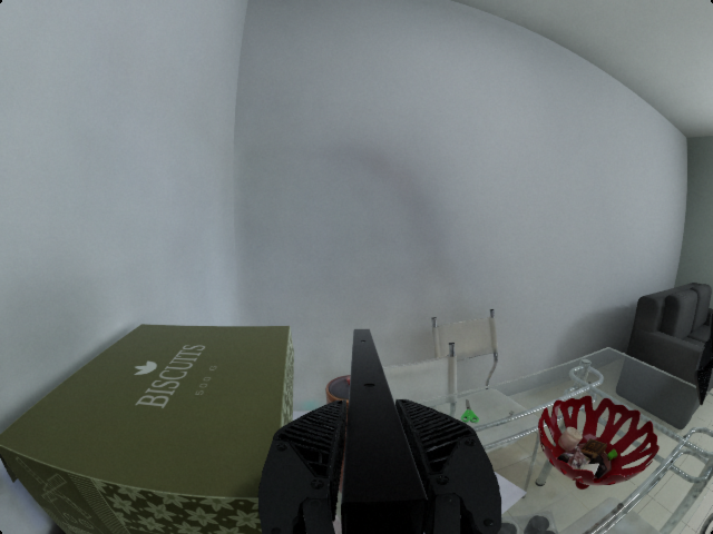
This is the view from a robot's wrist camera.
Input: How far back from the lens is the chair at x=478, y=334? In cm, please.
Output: Roughly 139.6 cm from the viewpoint.
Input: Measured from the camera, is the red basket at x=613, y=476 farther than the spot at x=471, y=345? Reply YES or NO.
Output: NO
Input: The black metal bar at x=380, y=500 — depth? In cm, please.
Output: I'd say 6.9 cm.
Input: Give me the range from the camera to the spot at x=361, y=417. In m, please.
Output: That's 0.132 m.
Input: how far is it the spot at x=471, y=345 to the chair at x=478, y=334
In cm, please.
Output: roughly 6.7 cm
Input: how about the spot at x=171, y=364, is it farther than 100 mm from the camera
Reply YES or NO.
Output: YES
